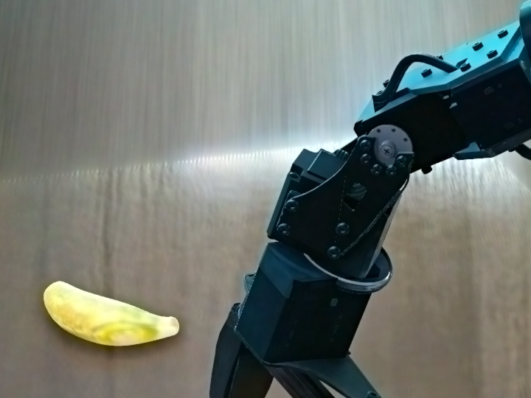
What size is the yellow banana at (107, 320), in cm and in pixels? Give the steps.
Physical size: about 6.4 cm
Edges: (44, 301), (161, 338)
Size in the image = sqrt((161 - 44)^2 + (338 - 301)^2) = 123 px
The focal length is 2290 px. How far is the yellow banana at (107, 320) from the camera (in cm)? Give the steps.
Depth = focal length * physical size / size in the image = 2290 * 6.4 / 123 = 119.2 cm
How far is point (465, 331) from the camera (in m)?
1.169
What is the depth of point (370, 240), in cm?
95.5
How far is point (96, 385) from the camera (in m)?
1.154
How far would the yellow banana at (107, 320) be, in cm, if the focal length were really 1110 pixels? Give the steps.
Depth = focal length * physical size / size in the image = 1110 * 6.4 / 123 = 57.8 cm
